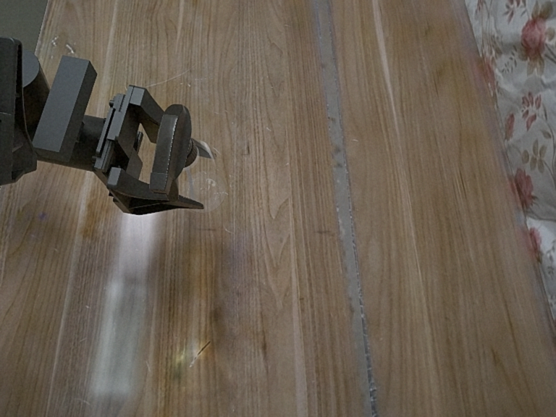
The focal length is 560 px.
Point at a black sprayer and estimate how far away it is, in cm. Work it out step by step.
Pixel: (171, 145)
Opposite edges: (167, 198), (184, 105)
Apparent size = sqrt((184 - 167)**2 + (198 - 105)**2) = 95 px
Actual size ~ 8.9 cm
Distance from the camera = focal length * actual size / apparent size = 560 * 8.9 / 95 = 52.5 cm
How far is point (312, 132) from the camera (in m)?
0.852
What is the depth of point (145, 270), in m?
0.713
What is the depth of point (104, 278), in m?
0.701
